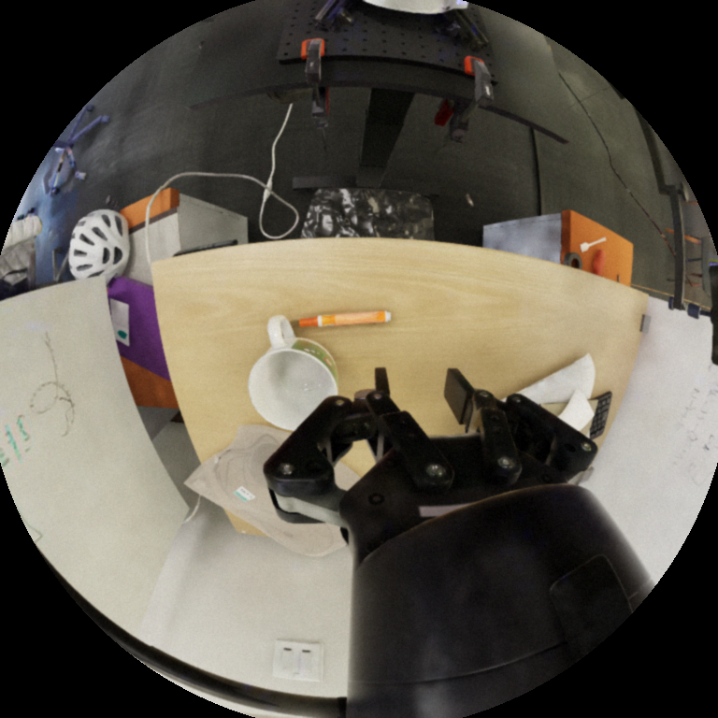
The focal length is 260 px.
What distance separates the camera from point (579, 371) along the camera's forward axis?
39.8 centimetres

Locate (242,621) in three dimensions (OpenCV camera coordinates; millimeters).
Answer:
(-298, 672, 361)

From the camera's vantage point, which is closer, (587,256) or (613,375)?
(613,375)

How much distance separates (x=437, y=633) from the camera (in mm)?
21

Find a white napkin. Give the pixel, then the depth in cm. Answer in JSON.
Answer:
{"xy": [573, 417], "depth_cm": 40.0}

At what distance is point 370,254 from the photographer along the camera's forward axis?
1.128ft

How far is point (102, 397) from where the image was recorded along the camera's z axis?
0.347m

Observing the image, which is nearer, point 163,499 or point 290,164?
point 163,499

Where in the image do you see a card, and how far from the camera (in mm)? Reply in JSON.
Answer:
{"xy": [122, 317], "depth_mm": 455}

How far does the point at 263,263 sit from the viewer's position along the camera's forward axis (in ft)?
1.117

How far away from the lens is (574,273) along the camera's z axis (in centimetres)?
35.3

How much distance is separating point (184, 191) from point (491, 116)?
4.976ft

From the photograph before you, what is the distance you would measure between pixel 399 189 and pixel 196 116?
3.628 feet

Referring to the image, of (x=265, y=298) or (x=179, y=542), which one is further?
(x=179, y=542)

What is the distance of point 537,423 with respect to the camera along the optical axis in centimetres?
10.1

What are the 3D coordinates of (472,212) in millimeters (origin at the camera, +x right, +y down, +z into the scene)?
(502, -646, 934)

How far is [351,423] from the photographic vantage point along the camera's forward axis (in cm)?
11.8

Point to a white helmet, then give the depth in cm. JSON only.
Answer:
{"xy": [103, 238], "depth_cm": 34.2}

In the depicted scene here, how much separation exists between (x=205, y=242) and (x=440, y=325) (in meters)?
0.670

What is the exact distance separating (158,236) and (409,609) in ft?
2.308
